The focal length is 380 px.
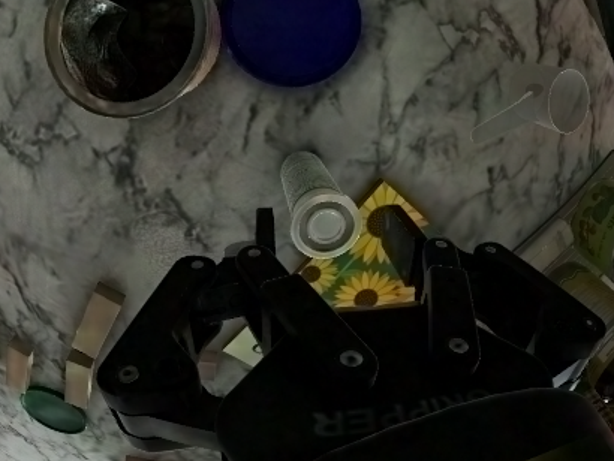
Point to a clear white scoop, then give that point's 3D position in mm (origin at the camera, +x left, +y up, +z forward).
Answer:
(568, 104), at (-200, 91, 226)

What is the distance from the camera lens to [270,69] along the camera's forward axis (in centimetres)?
21.2

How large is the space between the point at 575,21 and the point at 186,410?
14.15 inches

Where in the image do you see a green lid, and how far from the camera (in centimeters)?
[68,415], 33.3 centimeters

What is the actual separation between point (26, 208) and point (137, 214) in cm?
9.5

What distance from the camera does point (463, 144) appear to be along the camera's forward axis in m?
0.257

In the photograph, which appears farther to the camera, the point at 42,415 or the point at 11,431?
the point at 11,431

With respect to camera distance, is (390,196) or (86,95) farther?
(390,196)

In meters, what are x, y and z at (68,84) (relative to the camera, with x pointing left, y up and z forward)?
(0.115, 0.071, 0.146)

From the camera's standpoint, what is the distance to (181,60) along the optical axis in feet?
0.591

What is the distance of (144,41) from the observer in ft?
0.568

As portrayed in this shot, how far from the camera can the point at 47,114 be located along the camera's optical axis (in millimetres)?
202

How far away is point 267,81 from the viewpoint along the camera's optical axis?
21.2cm

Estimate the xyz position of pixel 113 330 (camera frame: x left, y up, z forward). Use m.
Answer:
(0.166, -0.089, 0.288)

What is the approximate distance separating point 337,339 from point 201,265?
0.175 feet

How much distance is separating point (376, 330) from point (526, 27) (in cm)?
26.4

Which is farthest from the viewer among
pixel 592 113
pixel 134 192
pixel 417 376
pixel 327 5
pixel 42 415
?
pixel 42 415

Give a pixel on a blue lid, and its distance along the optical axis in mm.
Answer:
[319,30], 206 mm

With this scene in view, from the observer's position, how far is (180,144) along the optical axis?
229 mm

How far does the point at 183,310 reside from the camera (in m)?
0.096

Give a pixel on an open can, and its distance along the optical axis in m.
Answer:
(135, 27), 0.168 m
